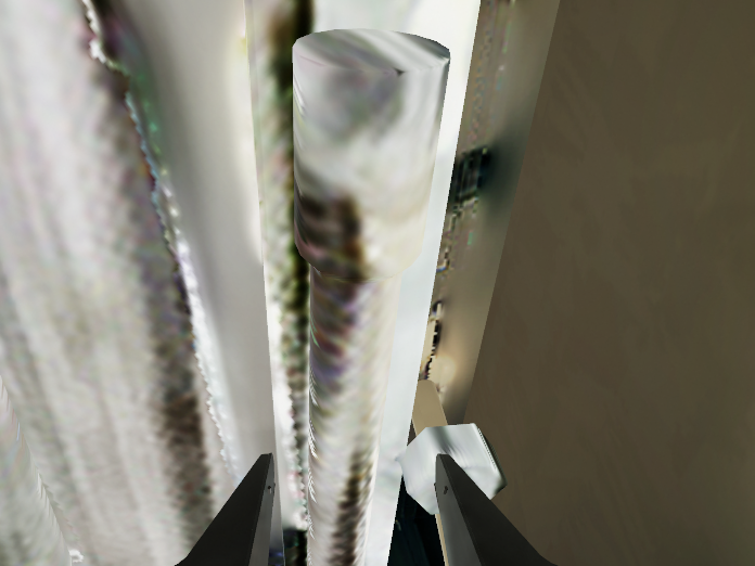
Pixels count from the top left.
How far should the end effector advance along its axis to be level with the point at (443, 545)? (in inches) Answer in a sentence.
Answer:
Along the tool axis, the point at (443, 545) sits beyond the tool tip by 2.0 inches.
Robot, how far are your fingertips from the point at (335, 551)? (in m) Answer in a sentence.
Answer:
Measured at the fingertips, my distance to the point at (335, 551) is 0.024 meters.
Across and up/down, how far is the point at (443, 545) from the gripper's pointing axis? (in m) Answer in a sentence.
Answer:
In the gripper frame, pointing the fingers straight at the point at (443, 545) calls for a shift of 0.027 meters right and 0.066 meters down.
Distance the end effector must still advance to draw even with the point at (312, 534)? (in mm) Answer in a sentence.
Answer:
The gripper's remaining advance to be level with the point at (312, 534) is 7 millimeters.
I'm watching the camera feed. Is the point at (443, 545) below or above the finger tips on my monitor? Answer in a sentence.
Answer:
The point at (443, 545) appears below the finger tips in the camera image.
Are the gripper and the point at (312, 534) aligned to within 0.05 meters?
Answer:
Yes
